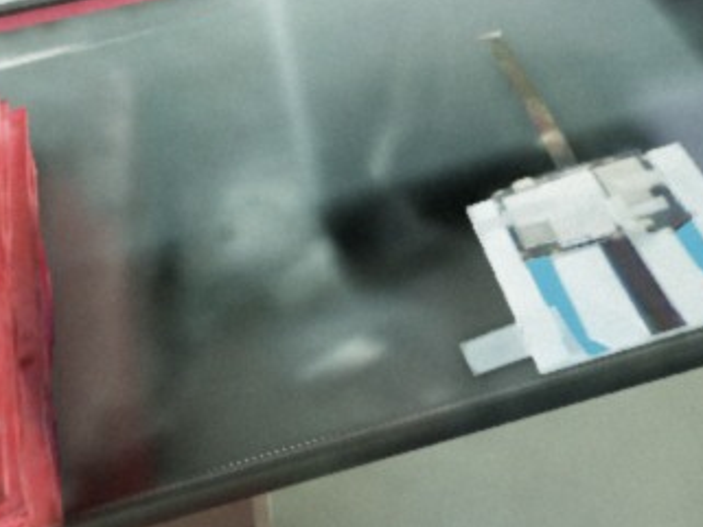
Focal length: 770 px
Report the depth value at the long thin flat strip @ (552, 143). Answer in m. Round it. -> 0.45
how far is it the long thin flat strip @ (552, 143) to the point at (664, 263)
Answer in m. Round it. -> 0.11
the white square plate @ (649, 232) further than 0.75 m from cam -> No.
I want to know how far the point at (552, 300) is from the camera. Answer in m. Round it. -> 0.38
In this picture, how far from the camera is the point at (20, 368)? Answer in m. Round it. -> 0.39
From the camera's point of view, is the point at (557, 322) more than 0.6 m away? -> No.
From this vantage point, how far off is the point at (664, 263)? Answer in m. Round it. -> 0.38
